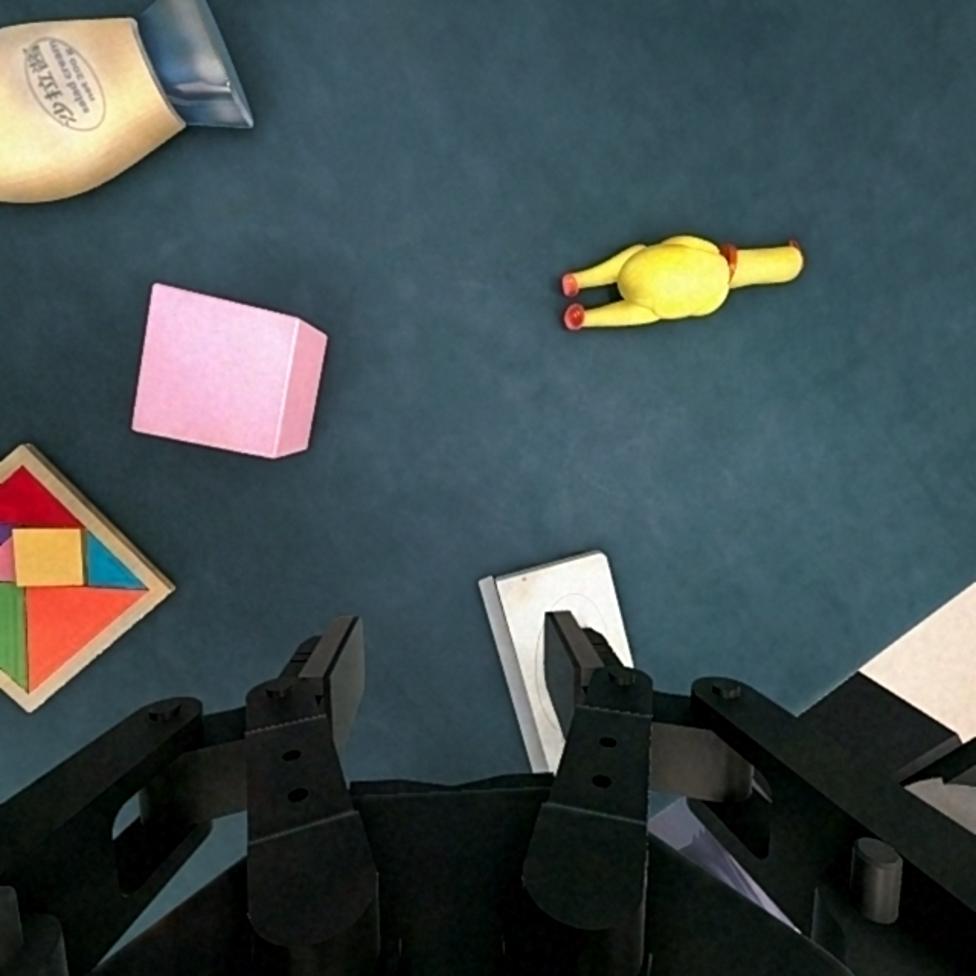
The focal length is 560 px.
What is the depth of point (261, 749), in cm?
8.1
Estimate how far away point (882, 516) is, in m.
0.38
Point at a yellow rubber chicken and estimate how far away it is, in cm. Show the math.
Position in the image: (696, 279)
Edge pixels: (565, 293), (803, 260)
Size in pixels = √((803 - 565)² + (293 - 260)²) = 240 px
True size ≈ 14.4 cm
Depth = focal length × true size / size in pixels = 560 × 14.4 / 240 = 33.6 cm
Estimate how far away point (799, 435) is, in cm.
37.0
